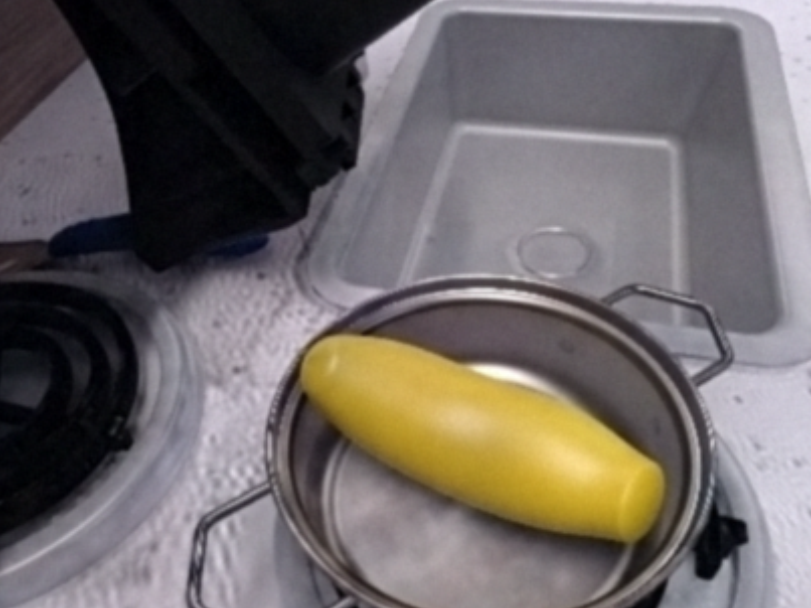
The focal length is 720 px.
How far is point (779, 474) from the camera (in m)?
0.205
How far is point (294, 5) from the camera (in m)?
0.184
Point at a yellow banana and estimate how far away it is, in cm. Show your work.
Position in the image: (437, 441)
Edge pixels: (299, 372), (659, 507)
Apparent size = √((659 - 299)² + (507 - 372)²) = 384 px
Physical size ≈ 8.3 cm
Distance = focal length · physical size / apparent size = 720 · 8.3 / 384 = 15.6 cm
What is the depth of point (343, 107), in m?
0.224
